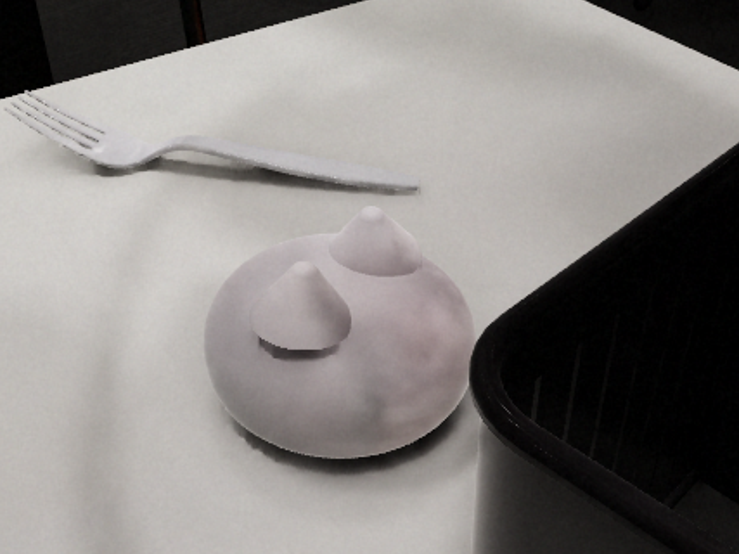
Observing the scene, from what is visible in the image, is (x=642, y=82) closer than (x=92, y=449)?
No

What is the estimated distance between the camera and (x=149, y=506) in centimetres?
22.6

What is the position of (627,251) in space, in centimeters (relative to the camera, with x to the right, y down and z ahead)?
(3.7, -0.4, 12.9)

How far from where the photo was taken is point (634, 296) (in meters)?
0.138

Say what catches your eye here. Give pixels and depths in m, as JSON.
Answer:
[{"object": "fork", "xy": [134, 151], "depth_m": 0.351}]

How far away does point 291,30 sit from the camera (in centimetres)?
44.8

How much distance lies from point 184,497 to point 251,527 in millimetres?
20

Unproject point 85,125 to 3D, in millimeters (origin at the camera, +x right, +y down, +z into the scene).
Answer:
(-114, -61, 355)

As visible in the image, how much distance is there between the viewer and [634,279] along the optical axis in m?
0.135

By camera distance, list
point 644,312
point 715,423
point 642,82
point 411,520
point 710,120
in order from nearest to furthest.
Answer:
point 644,312 < point 715,423 < point 411,520 < point 710,120 < point 642,82

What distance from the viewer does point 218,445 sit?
241 mm

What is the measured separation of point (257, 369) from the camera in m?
0.226

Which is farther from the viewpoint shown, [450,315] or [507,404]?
[450,315]

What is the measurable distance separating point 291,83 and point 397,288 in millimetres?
190

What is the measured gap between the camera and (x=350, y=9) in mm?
469

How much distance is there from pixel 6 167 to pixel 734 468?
279mm

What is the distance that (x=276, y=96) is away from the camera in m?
0.394

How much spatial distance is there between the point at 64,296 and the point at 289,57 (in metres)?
0.186
